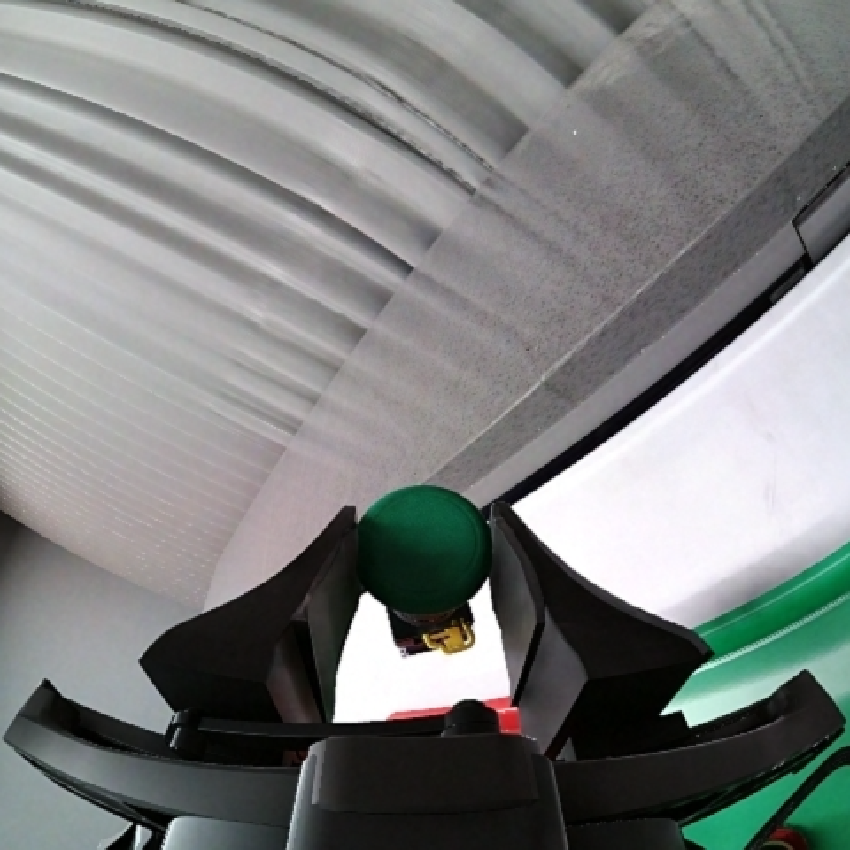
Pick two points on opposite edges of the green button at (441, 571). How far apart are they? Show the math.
True size: about 3.4 cm
Endpoints: (355, 571), (490, 571)
Size in the image = 490 - 355 = 135 px
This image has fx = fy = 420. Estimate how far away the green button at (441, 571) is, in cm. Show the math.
Depth = focal length * true size / size in the image = 420 * 3.4 / 135 = 10.6 cm
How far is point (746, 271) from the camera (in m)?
0.223
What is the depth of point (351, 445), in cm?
64.3
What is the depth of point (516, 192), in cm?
52.5
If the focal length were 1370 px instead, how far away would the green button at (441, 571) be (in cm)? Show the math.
Depth = focal length * true size / size in the image = 1370 * 3.4 / 135 = 34.5 cm
